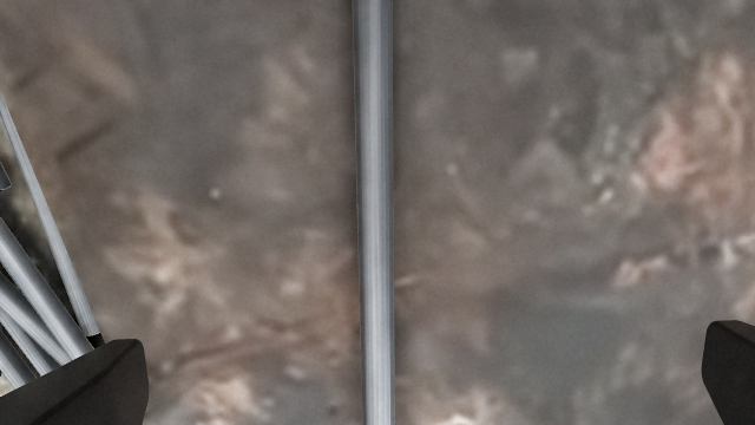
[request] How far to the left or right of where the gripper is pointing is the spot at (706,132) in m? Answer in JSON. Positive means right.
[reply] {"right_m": 0.048}
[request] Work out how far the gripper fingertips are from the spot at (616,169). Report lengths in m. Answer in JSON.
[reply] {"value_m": 0.046}
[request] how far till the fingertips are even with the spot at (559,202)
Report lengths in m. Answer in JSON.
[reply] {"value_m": 0.017}
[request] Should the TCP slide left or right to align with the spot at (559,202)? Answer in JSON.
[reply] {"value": "right"}
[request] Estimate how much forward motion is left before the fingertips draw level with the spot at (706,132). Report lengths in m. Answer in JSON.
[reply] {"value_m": 0.017}
